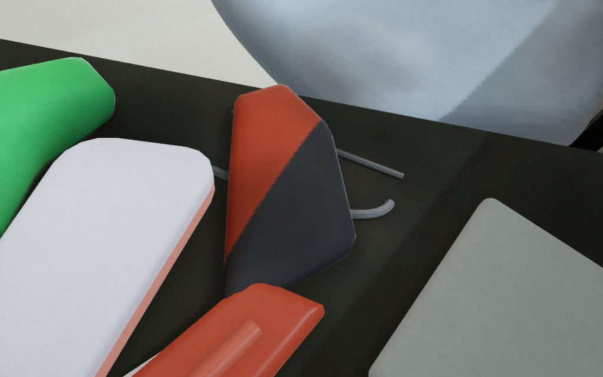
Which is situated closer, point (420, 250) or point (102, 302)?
point (102, 302)

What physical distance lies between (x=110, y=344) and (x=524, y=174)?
0.452 feet

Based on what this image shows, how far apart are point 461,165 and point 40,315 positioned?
0.128 meters

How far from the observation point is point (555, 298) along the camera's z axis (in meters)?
0.098

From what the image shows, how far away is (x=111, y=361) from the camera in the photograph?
0.079m

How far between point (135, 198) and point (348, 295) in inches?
2.39

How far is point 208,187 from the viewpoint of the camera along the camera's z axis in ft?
0.339

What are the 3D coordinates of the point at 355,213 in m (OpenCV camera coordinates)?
(0.016, 0.008, 0.113)

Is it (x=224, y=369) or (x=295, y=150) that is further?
(x=295, y=150)

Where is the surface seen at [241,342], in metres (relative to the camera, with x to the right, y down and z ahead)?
(-0.013, 0.033, 0.080)

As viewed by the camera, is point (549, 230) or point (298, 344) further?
point (549, 230)

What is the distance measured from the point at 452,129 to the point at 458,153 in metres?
0.012

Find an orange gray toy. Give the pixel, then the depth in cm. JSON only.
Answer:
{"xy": [287, 167], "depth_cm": 10.8}

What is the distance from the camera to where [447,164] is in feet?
0.436

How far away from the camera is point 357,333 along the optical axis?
0.311 ft

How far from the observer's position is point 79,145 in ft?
0.338

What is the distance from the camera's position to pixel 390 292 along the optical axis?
10.2 centimetres

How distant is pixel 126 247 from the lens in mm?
86
